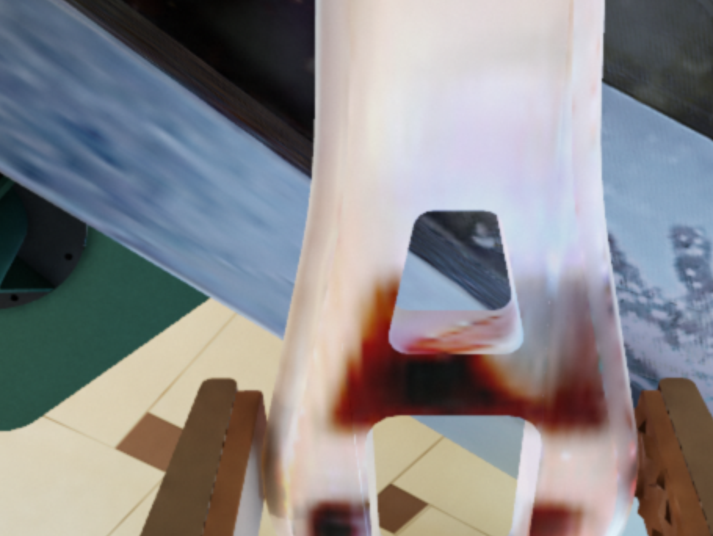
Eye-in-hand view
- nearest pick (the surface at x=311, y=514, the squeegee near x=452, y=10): The squeegee near x=452, y=10.
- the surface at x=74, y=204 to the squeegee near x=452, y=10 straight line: 4.7 in.
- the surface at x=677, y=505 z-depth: 3.2 in.
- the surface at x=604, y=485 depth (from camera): 3.6 in.
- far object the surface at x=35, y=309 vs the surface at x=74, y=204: The surface at x=35, y=309.
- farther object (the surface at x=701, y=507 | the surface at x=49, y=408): The surface at x=49, y=408.
